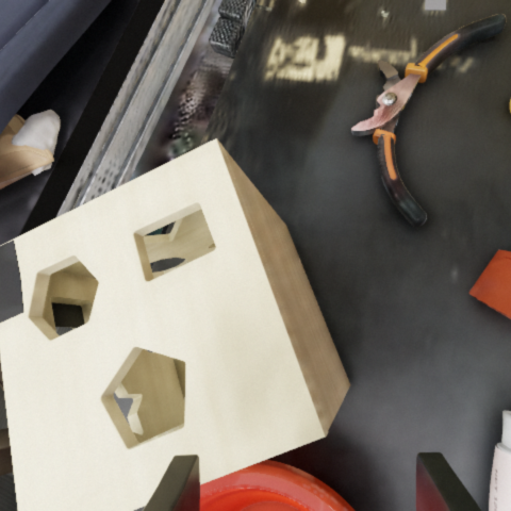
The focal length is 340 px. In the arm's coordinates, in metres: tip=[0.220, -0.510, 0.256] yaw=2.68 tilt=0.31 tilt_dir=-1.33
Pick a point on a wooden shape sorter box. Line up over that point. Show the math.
Wooden shape sorter box: pixel (212, 362)
Going straight down, the gripper lands at: (349, 393)
Gap right in the picture ≈ -0.046 m
Gap up in the picture ≈ 0.031 m
Picture right, in the arm's axes = (cos(yaw), sin(yaw)) = (cos(2.68), sin(2.68)) = (-0.895, 0.445)
Picture up, in the arm's axes = (-sin(yaw), cos(yaw)) = (-0.445, -0.895)
Move = gap right · picture right + gap up · picture up = -0.046 · (-0.895, 0.445) + 0.031 · (-0.445, -0.895) = (0.027, -0.048) m
Target = tip + move = (0.220, -0.510) + (0.027, -0.048) = (0.247, -0.558) m
Length of the move = √(0.027² + (-0.048)²) = 0.055 m
Lined up already (within 0.02 m)? 0.055 ≥ 0.02, so no
